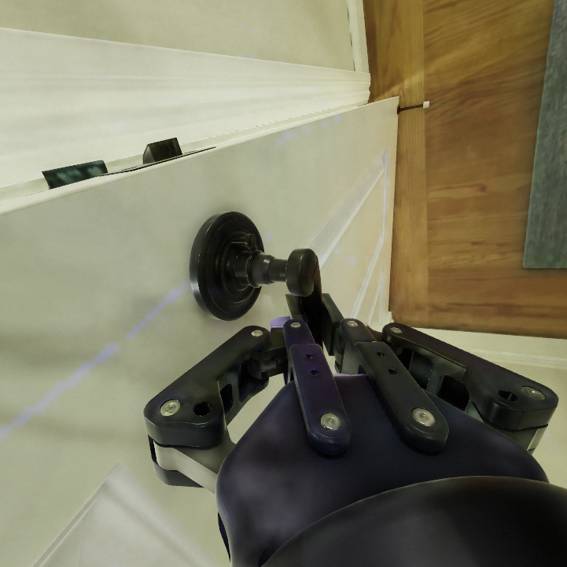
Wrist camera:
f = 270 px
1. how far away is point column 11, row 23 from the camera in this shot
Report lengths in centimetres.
Roughly 14.0 centimetres.
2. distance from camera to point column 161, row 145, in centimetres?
Around 12.8 centimetres.
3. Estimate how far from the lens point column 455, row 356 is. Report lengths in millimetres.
Maybe 105 millimetres.
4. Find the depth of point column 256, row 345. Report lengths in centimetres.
Looks like 10.9 centimetres.
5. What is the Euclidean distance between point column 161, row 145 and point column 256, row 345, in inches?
Around 4.1 inches.
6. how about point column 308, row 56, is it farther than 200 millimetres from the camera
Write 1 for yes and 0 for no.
1
